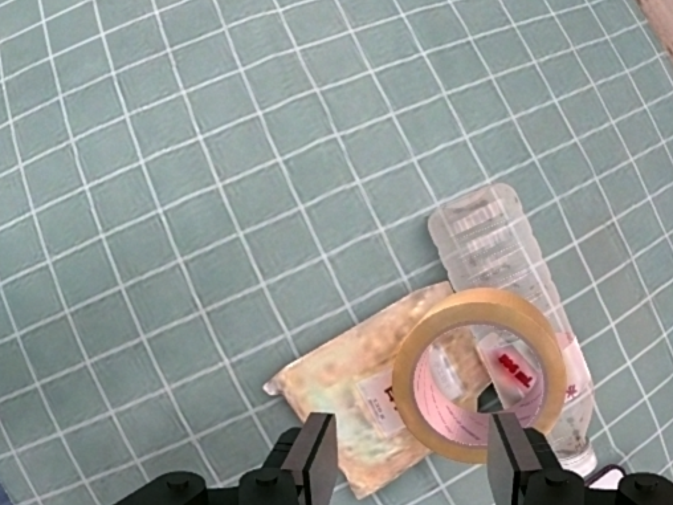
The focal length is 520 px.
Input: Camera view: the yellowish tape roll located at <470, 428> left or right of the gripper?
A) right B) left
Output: A
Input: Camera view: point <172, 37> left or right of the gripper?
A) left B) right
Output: A
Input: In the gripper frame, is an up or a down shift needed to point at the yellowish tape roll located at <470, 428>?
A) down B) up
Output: A
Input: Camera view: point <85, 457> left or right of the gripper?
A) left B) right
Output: A
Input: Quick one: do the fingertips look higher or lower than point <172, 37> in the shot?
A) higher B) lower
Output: B
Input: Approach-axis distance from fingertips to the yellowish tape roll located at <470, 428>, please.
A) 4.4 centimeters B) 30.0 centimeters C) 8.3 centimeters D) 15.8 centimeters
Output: D
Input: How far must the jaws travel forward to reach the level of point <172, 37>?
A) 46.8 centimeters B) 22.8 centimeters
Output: B
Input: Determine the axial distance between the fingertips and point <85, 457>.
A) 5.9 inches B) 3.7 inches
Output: A
